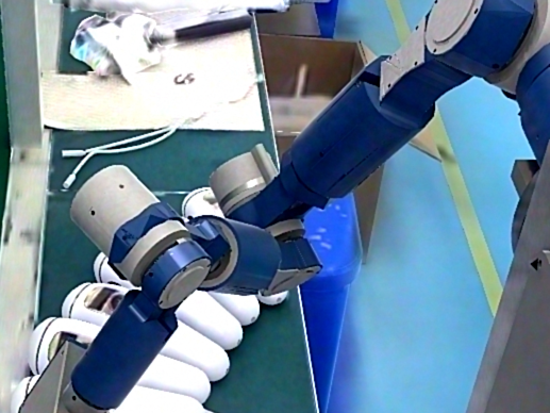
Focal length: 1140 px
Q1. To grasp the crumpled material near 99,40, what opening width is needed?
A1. Approximately 0.12 m.

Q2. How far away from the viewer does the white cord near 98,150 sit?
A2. Approximately 1.48 m.

